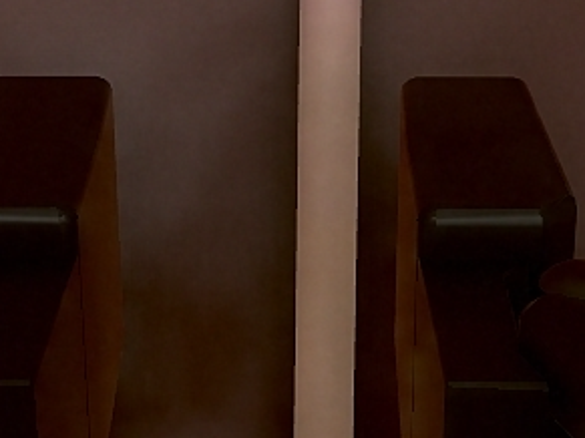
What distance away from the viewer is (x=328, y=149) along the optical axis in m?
0.12

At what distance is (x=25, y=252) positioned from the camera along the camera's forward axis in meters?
0.08

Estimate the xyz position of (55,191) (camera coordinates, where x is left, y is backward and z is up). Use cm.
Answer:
(1.2, -8.0, 0.1)

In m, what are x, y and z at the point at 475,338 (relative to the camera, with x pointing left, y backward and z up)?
(-0.008, -0.072, -0.005)

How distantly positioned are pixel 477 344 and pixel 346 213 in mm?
50

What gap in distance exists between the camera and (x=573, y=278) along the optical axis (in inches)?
2.91

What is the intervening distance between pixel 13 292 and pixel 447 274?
0.02m

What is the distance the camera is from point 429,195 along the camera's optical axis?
0.262ft

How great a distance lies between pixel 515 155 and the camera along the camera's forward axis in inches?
3.33

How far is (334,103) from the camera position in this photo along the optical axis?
0.398 feet

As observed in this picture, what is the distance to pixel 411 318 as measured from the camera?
8.4 cm

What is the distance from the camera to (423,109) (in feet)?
0.30

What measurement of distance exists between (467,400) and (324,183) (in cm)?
5.3

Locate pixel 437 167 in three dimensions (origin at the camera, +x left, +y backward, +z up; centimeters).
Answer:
(-0.7, -8.3, 0.3)

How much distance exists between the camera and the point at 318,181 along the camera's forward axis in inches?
4.77
